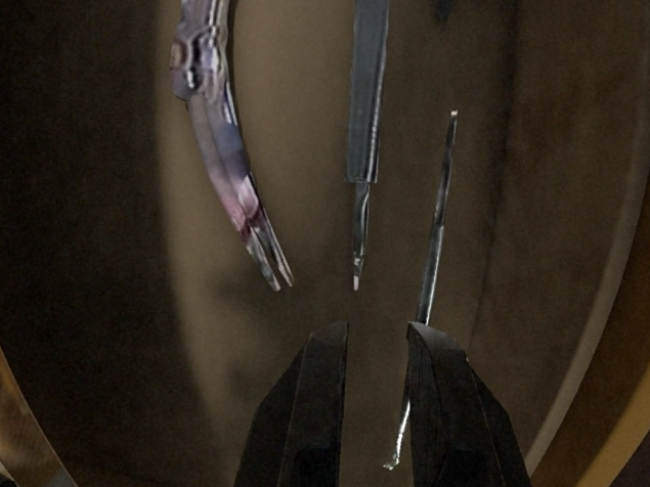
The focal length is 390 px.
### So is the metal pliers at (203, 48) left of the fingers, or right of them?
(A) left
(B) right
A

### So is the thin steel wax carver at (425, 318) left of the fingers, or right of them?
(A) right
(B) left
A

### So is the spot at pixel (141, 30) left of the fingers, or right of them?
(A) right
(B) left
B

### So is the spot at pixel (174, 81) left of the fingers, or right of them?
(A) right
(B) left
B

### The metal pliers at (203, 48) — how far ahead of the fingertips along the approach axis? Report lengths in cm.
1.3 centimeters

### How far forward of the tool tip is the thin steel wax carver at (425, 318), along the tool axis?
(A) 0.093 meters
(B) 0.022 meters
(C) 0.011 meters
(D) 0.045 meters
B

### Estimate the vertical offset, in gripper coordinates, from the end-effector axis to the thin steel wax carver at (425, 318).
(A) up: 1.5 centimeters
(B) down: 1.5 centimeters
B

